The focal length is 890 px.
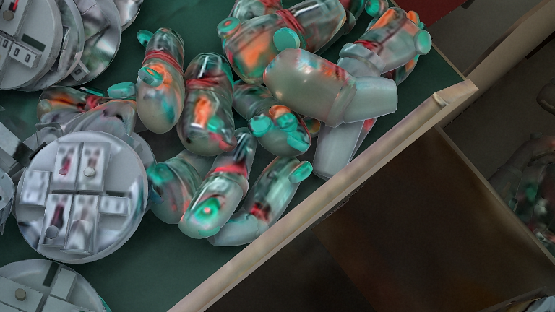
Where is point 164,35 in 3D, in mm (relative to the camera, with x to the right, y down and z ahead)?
(-111, -118, 873)

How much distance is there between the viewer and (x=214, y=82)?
85.5 cm

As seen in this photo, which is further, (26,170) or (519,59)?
(519,59)

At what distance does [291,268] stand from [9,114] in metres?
0.87

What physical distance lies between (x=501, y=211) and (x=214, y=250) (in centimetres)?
43.0

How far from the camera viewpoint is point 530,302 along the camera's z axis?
107.5cm

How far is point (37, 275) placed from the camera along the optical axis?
0.75 metres

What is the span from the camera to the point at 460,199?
117.5cm

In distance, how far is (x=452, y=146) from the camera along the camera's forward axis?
3.669 feet

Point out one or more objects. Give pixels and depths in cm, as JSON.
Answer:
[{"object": "grey round disc", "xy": [89, 170], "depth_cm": 73.5}]

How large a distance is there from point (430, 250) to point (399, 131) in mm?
564

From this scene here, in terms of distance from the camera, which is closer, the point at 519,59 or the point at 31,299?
the point at 31,299

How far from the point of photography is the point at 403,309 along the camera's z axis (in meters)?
1.53

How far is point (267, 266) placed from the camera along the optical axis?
1.64 m

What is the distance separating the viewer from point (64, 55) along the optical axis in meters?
0.83

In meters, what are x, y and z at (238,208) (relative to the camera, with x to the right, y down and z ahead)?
(-0.039, 0.052, 0.875)

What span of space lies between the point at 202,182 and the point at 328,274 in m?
0.88

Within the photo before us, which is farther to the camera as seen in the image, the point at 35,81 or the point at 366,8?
the point at 366,8
